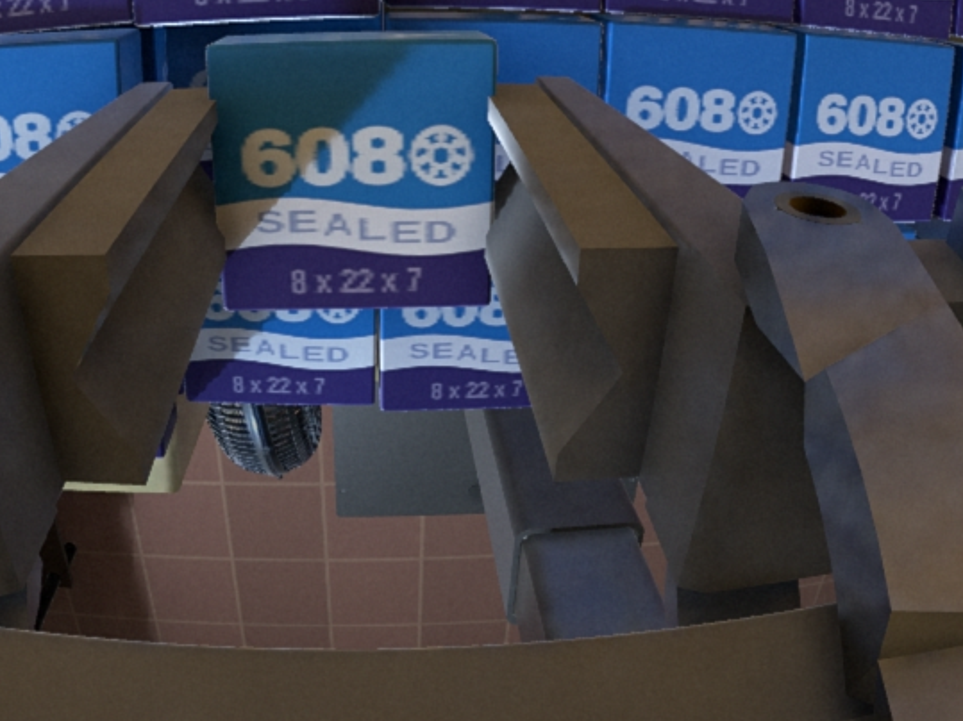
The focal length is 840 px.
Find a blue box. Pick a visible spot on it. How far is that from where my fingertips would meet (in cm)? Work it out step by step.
Where the fingertips would meet: at (354, 160), depth ≈ 11.2 cm
Blue box: at (309, 127), depth ≈ 10.3 cm
Forward = object depth - fingertip depth = 10.3 - 11.2 = -0.9 cm
Right of the fingertips ≈ -0.5 cm
Down from the fingertips ≈ -0.3 cm
Straight-line distance = sqrt(forward^2 + right^2 + down^2) = sqrt((-0.9)^2 + (-0.5)^2 + (-0.3)^2) = 1.1 cm
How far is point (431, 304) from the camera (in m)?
0.111
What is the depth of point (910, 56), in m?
0.131
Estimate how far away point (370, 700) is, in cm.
2.3
